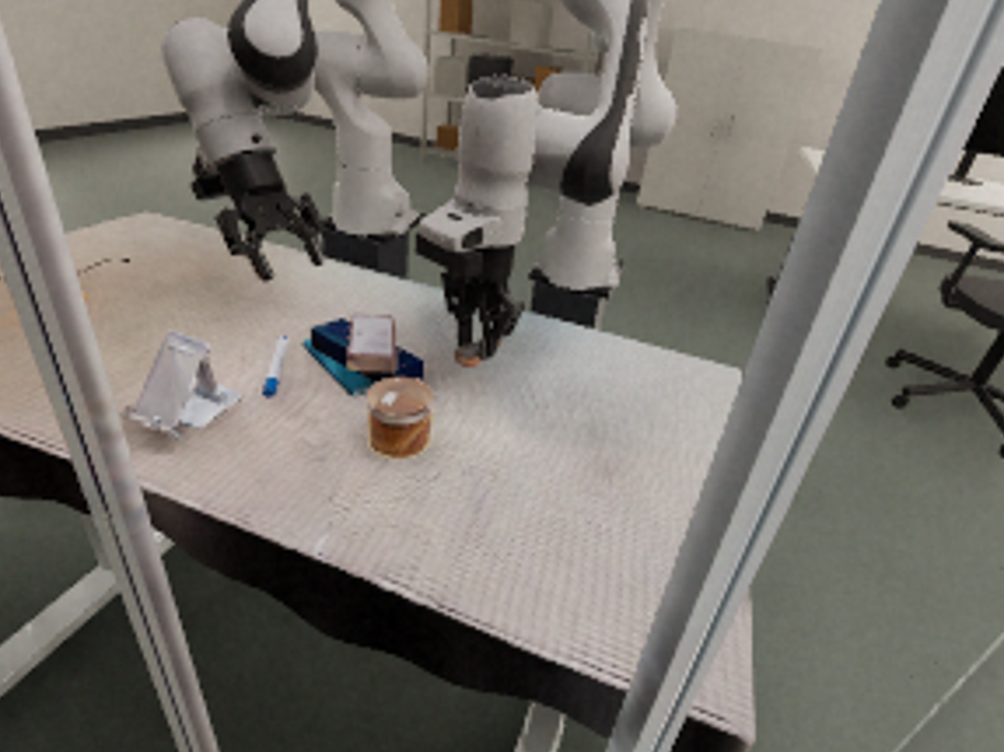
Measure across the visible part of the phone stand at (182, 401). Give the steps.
Actual size ≈ 9.3 cm
Endpoints: (164, 433), (207, 360)
Apparent size = √((207 - 164)² + (433 - 360)²) = 85 px
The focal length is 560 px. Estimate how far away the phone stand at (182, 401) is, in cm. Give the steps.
Distance = focal length · actual size / apparent size = 560 · 9.3 / 85 = 61.3 cm
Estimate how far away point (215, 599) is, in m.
1.183
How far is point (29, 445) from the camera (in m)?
0.610
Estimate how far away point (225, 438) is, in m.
0.655
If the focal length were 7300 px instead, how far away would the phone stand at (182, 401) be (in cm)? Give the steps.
Distance = focal length · actual size / apparent size = 7300 · 9.3 / 85 = 798.7 cm
